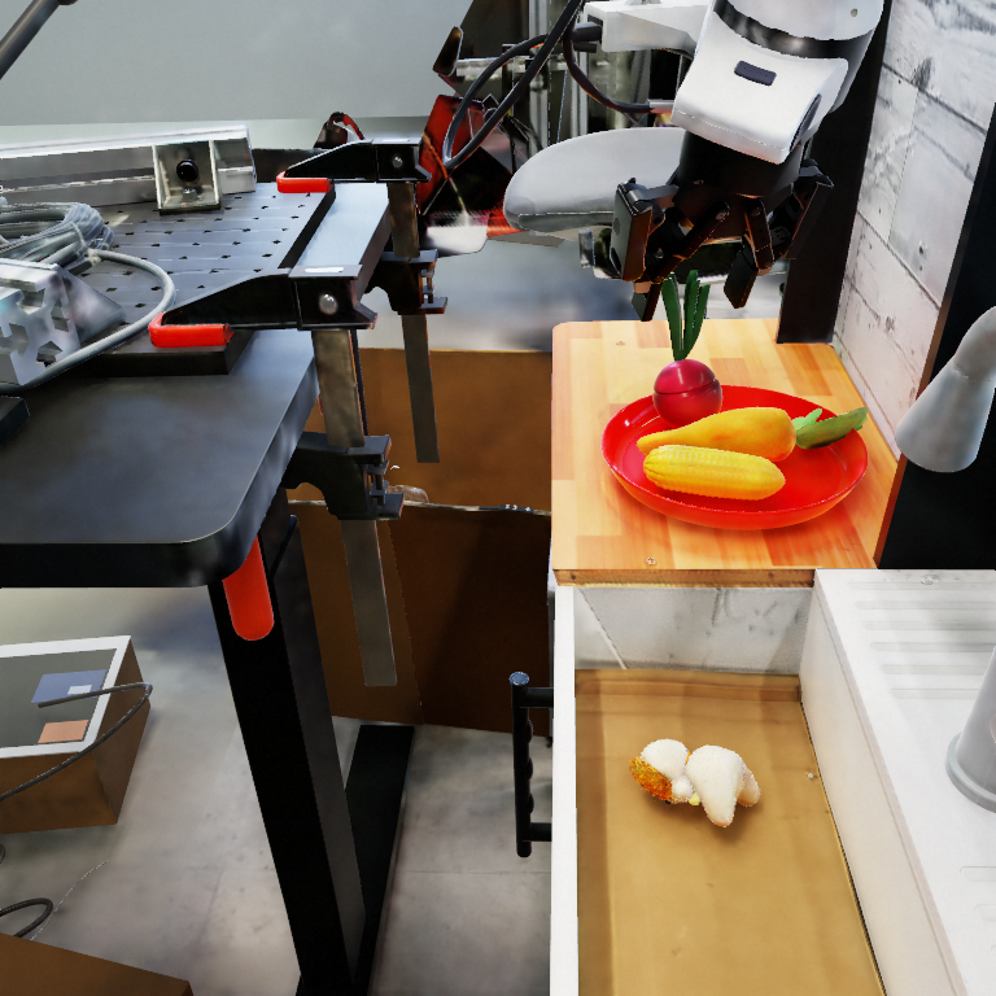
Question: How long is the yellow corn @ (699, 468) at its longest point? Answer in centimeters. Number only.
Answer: 9.2

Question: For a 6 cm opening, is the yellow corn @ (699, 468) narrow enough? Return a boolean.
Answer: true

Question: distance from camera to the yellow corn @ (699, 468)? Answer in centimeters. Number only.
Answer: 65.5

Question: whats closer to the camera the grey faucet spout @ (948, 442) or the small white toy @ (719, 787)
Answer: grey faucet spout

